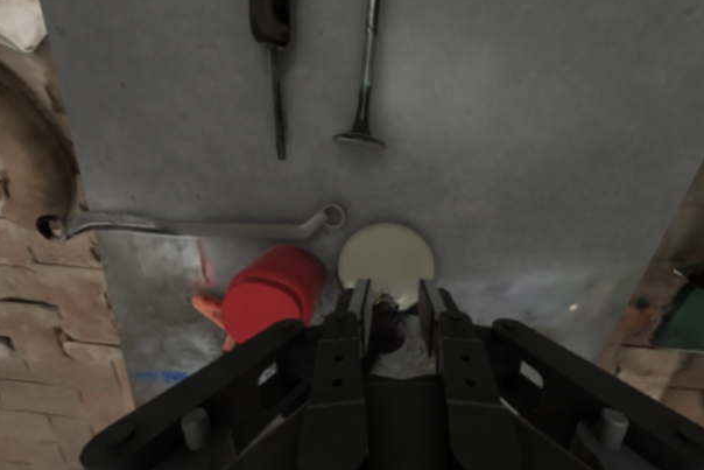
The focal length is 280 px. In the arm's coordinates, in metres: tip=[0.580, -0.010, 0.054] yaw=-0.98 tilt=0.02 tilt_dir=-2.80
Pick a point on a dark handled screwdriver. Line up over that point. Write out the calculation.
Dark handled screwdriver: at (273, 1)
Where the gripper would land: (393, 243)
Gap right in the image ≈ -0.072 m
Gap up in the image ≈ 0.154 m
Image right, in the arm's axes = (cos(yaw), sin(yaw)) = (cos(-0.98), sin(-0.98)) = (0.557, -0.830)
Image up, in the arm's axes = (-sin(yaw), cos(yaw)) = (0.830, 0.557)
Move = gap right * image right + gap up * image up = -0.072 * (0.557, -0.830) + 0.154 * (0.830, 0.557) = (0.088, 0.146) m
Goal = tip + move = (0.580, -0.010) + (0.088, 0.146) = (0.668, 0.136) m
Length of the move = sqrt(0.088^2 + 0.146^2) = 0.170 m
Lined up already (within 0.02 m)? 0.170 >= 0.02, so no
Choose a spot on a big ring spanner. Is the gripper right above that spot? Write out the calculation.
Big ring spanner: at (213, 228)
Where the gripper would land: (393, 243)
Gap right in the image ≈ -0.147 m
Gap up in the image ≈ 0.014 m
Image right, in the arm's axes = (cos(yaw), sin(yaw)) = (cos(-0.98), sin(-0.98)) = (0.557, -0.830)
Image up, in the arm's axes = (-sin(yaw), cos(yaw)) = (0.830, 0.557)
Move = gap right * image right + gap up * image up = -0.147 * (0.557, -0.830) + 0.014 * (0.830, 0.557) = (-0.070, 0.130) m
Goal = tip + move = (0.580, -0.010) + (-0.070, 0.130) = (0.510, 0.120) m
Length of the move = sqrt((-0.070)^2 + 0.130^2) = 0.148 m
Lined up (within 0.02 m)? 0.148 >= 0.02, so no
